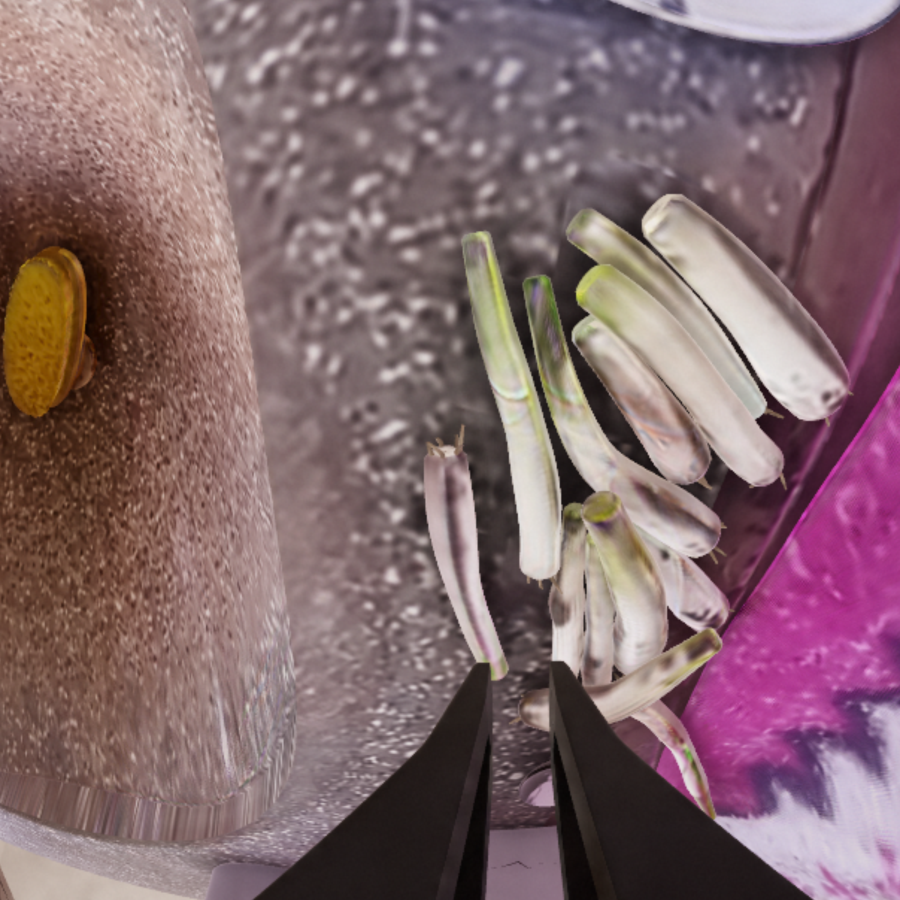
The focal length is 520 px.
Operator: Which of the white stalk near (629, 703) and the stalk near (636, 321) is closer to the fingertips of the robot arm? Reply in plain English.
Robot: Of the white stalk near (629, 703) and the stalk near (636, 321), the one with less distance to the fingertips is the white stalk.
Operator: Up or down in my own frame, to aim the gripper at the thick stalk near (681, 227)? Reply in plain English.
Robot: For pointing at the thick stalk near (681, 227), the required vertical shift in the gripper frame is up.
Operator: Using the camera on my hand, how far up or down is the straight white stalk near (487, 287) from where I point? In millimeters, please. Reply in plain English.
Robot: The tool-frame vertical offset from the gripper line to the straight white stalk near (487, 287) comes out to 78 mm up.
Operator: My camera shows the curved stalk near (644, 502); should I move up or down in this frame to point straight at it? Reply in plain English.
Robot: In the camera picture, the vertical way to aim at the curved stalk near (644, 502) is up.
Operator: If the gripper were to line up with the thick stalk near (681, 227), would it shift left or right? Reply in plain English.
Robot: Measured against the claw, the thick stalk near (681, 227) lies right.
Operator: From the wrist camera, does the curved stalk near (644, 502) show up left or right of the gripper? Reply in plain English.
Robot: With the gripper as reference, the curved stalk near (644, 502) sits to the right.
